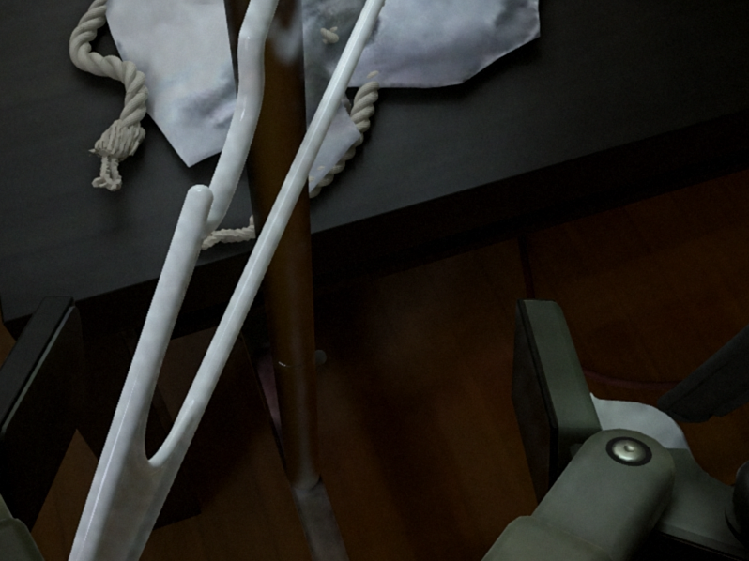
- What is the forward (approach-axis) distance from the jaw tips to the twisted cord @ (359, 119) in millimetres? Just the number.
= 354
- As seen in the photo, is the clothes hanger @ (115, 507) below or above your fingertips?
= Below.
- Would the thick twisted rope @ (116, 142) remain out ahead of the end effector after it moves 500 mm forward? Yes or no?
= No.
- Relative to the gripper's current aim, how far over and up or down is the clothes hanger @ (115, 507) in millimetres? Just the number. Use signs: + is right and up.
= -46, -66
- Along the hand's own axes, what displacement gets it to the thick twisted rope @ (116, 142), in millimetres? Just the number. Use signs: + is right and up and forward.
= -117, -97, 330
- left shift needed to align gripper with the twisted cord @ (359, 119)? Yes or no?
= No.
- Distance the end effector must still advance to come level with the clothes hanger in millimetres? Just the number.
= 24
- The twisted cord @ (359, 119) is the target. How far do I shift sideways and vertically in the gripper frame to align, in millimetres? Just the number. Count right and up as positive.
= 13, -93
